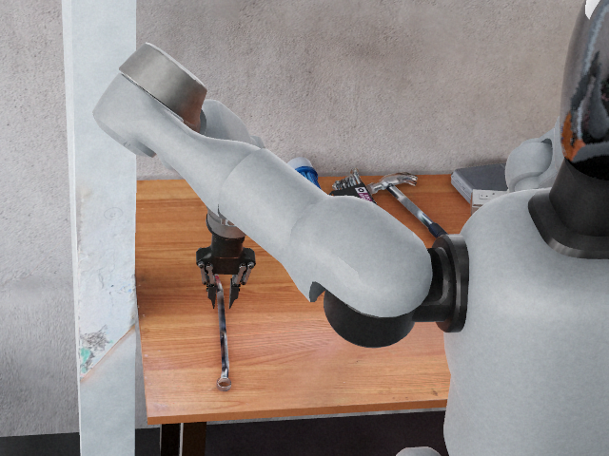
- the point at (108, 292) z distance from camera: 1.81 m.
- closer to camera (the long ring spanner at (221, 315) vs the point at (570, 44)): The point at (570, 44).
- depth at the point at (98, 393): 1.95 m.
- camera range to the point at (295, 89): 2.12 m.
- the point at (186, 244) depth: 2.03 m.
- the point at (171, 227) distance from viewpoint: 2.06 m.
